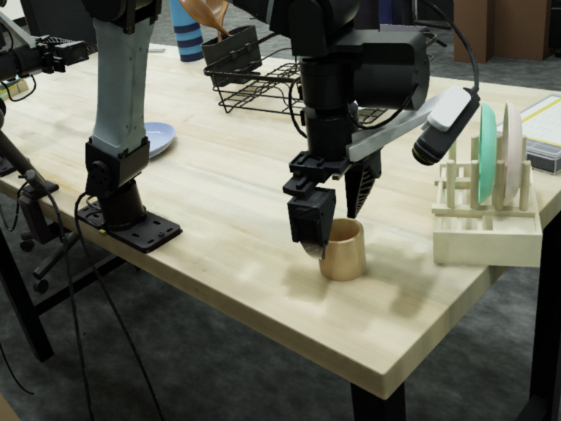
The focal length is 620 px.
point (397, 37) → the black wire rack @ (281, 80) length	577mm
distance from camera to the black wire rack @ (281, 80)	1154mm
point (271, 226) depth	885mm
